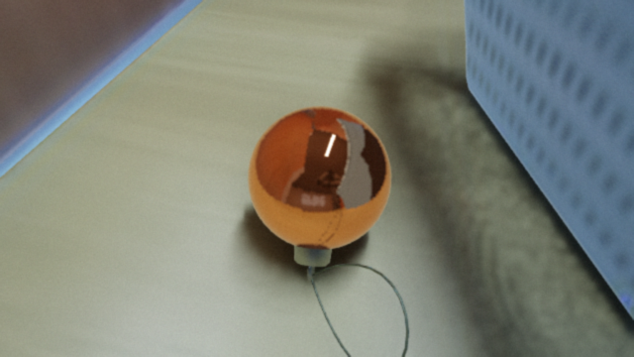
How far off is point x=307, y=224 from whoever took this picture?
(a) 11cm
(b) 30cm
(c) 19cm
Answer: (a)
What is the distance between the camera and the copper ball ornament at x=337, y=163?
(a) 23cm
(b) 5cm
(c) 3cm
(d) 11cm
Answer: (d)
Say the depth of point x=586, y=137.
(a) 7cm
(b) 4cm
(c) 12cm
(d) 22cm
Answer: (c)
In the actual world, the copper ball ornament at x=337, y=163 is how far from point x=601, y=138?
(a) 12cm
(b) 5cm
(c) 8cm
Answer: (c)
Now determine: point x=585, y=243 or point x=341, y=141, which is farther from the camera?
(a) point x=341, y=141
(b) point x=585, y=243
Answer: (b)
Determine whether point x=601, y=138 is located at a distance greater than 20cm from the camera.
(a) No
(b) Yes
Answer: (a)
